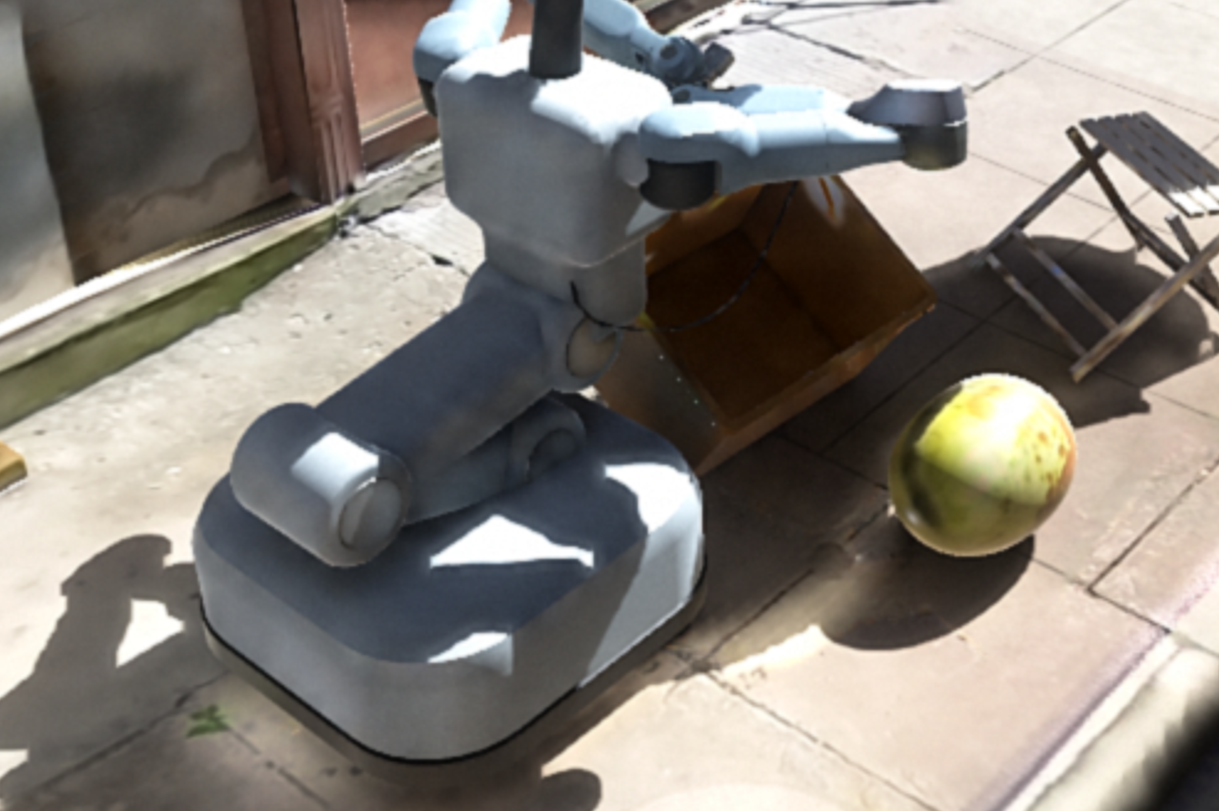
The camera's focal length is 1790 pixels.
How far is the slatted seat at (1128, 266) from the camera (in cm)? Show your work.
Physical size ≈ 41.1 cm
Opposite edges: (1066, 345), (1210, 163)
Size in pixels = √((1210 − 1066)² + (345 − 163)²) = 232 px
Depth = focal length × physical size ÷ size in pixels = 1790 × 41.1 ÷ 232 = 317.1 cm
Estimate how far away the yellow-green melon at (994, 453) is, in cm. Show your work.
Physical size ≈ 29.3 cm
Opposite edges: (914, 534), (1050, 398)
Size in pixels = √((1050 − 914)² + (534 − 398)²) = 192 px
Depth = focal length × physical size ÷ size in pixels = 1790 × 29.3 ÷ 192 = 273.2 cm
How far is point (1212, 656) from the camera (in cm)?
252.1
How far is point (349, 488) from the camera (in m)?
2.199
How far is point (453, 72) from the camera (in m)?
2.398
